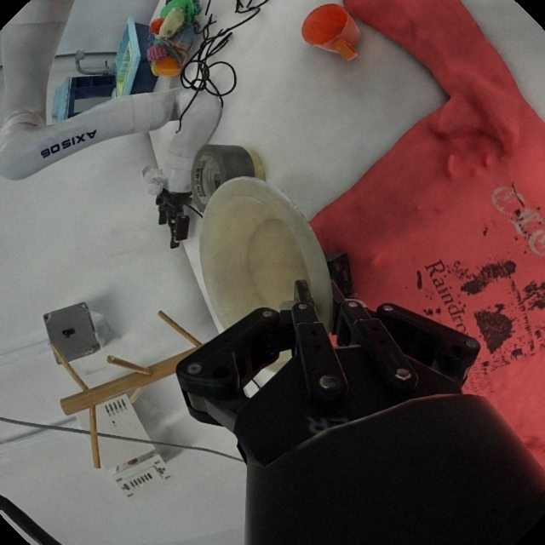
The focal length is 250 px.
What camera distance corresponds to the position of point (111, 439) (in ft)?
1.046

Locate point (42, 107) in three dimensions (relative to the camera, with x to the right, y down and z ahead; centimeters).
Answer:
(-35.5, -25.4, 20.7)

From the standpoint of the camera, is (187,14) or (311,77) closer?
(311,77)

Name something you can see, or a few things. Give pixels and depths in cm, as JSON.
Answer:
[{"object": "wooden mug tree", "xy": [140, 381], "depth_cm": 26.8}, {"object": "small orange toy cup", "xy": [316, 30], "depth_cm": 19.0}]

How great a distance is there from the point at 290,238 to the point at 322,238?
108 millimetres

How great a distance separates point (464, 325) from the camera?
18.9 cm

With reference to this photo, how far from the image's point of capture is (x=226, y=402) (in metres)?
0.077

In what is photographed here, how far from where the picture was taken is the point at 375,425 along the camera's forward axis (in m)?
0.036

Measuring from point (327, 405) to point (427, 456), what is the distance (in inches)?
1.65

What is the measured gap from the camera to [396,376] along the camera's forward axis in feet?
0.227

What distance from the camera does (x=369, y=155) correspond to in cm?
22.8

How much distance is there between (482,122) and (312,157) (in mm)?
198

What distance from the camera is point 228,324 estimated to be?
0.787ft

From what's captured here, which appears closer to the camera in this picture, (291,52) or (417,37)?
(417,37)

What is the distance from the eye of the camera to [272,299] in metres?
0.235

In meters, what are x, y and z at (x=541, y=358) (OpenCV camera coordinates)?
(0.251, 0.081, 0.126)

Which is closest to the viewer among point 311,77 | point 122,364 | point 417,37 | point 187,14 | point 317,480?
point 317,480

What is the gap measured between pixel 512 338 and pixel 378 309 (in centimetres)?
17.4
